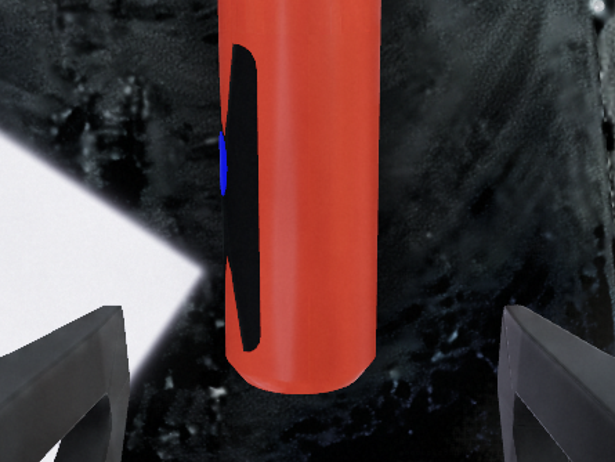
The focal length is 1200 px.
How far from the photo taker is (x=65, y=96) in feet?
0.769

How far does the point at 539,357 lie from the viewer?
0.142 m

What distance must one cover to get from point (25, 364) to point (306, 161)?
0.085 m

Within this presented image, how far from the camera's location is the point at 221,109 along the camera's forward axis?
21.6 cm

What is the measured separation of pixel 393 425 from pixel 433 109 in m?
0.067

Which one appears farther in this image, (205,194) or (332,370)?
(205,194)

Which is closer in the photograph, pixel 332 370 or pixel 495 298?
pixel 332 370

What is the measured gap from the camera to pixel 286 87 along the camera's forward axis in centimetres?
20.4

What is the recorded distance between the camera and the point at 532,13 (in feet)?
0.747

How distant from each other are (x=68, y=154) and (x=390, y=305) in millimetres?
71

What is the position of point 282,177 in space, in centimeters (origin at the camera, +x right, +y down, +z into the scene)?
(-0.4, -0.9, 20.8)

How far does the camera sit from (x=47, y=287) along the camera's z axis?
24.5cm

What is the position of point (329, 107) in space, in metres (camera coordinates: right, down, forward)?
(0.004, -0.021, 0.206)

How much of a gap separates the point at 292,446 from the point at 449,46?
0.089 metres

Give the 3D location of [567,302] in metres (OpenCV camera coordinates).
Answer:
(0.053, 0.014, 0.242)

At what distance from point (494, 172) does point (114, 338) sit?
99mm

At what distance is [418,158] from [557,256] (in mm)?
35

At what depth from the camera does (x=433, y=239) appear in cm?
24.0

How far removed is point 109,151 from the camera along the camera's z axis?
0.777 ft

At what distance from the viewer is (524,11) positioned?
22.8cm
